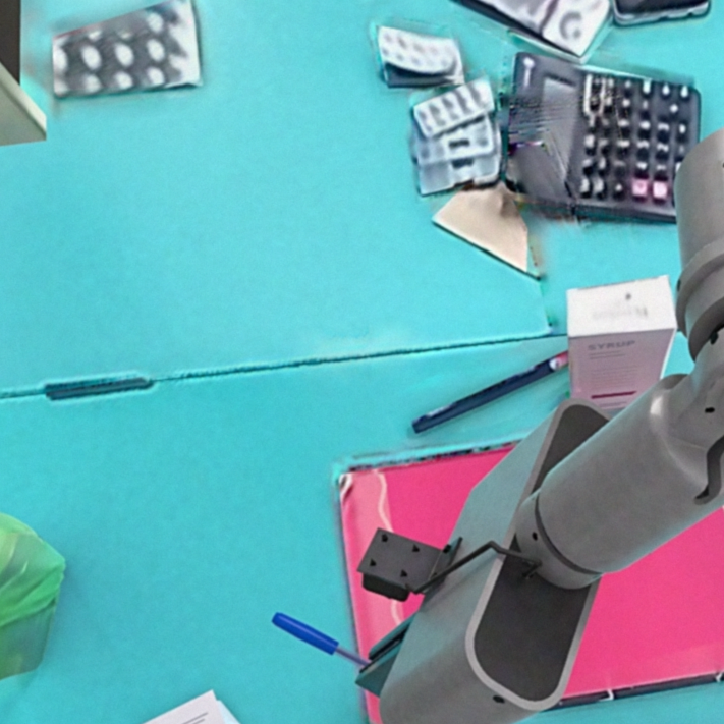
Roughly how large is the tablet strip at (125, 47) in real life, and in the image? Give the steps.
Real span ~ 11.8 cm
Edge pixels: (53, 57), (196, 39)
Apparent span = sqrt((196 - 53)**2 + (57 - 39)**2) = 144 px
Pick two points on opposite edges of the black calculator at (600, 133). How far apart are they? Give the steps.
Real span ~ 11.0 cm
Edge pixels: (589, 211), (610, 70)
Apparent span = sqrt((610 - 589)**2 + (211 - 70)**2) = 143 px
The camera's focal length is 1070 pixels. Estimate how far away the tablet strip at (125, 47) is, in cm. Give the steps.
Depth = focal length * real span / apparent span = 1070 * 11.8 / 144 = 87.7 cm
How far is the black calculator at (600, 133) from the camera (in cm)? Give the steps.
Depth = focal length * real span / apparent span = 1070 * 11.0 / 143 = 82.3 cm
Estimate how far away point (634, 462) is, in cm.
38.7
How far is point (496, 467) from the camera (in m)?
0.54
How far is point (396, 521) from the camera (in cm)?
75.3
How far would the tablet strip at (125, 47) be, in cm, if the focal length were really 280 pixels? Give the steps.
Depth = focal length * real span / apparent span = 280 * 11.8 / 144 = 22.9 cm
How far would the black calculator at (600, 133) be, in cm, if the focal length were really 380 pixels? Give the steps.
Depth = focal length * real span / apparent span = 380 * 11.0 / 143 = 29.2 cm
